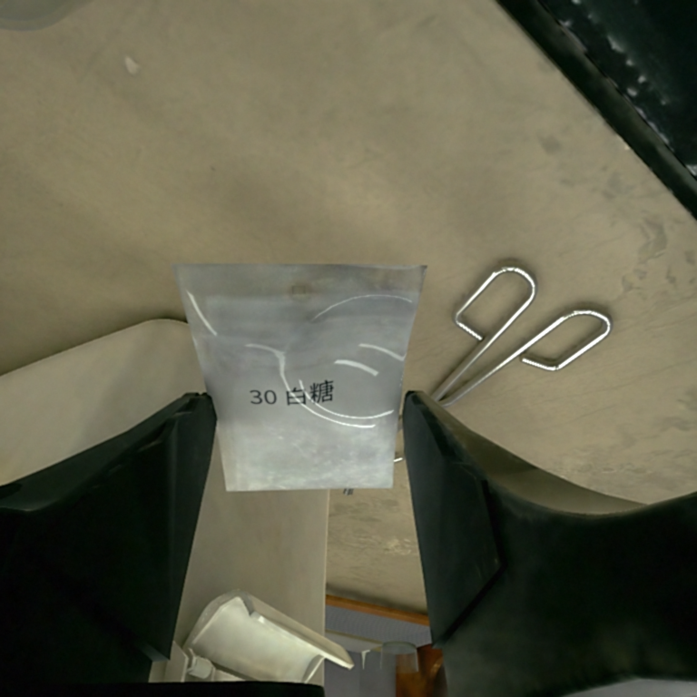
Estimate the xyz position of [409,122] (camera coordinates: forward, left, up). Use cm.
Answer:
(19.6, -2.4, 8.8)

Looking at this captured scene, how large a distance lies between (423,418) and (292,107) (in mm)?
139

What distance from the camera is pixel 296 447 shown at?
0.528 ft

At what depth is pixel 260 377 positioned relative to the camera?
0.140 m

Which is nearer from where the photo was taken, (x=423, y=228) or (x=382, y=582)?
(x=423, y=228)

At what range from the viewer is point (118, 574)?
0.089 meters

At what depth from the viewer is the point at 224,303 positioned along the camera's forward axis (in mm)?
126

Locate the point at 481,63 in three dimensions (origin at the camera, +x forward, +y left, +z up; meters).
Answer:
(0.179, -0.047, 0.101)

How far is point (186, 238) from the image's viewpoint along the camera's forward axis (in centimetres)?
24.4

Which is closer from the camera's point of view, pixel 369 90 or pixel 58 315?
pixel 369 90

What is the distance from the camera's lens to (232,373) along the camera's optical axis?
0.457 ft

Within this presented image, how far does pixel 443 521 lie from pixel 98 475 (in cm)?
6.6

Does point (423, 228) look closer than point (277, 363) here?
No

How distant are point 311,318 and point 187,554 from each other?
0.067 m

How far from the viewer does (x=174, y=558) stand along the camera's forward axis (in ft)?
0.382

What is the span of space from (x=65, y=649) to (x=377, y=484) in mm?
118

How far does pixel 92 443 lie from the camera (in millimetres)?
216
